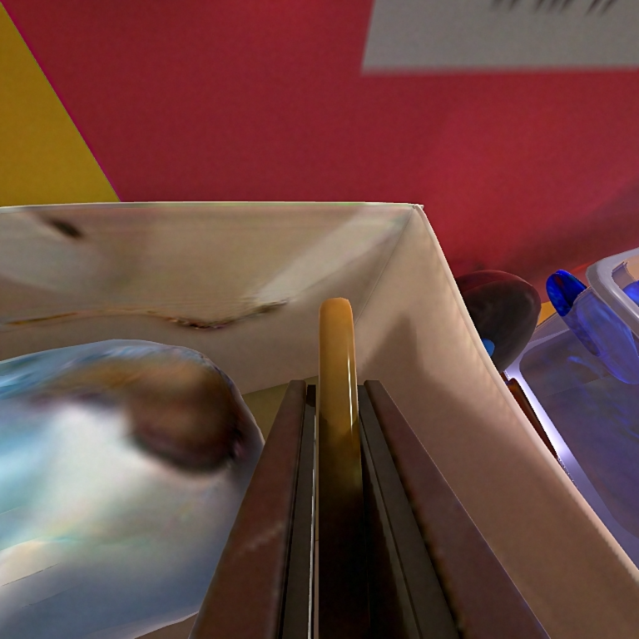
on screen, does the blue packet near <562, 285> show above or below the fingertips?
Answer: above
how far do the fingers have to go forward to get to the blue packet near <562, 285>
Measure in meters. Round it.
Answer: 0.16
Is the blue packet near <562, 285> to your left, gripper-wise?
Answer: no
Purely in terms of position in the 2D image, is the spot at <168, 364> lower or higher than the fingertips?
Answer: higher
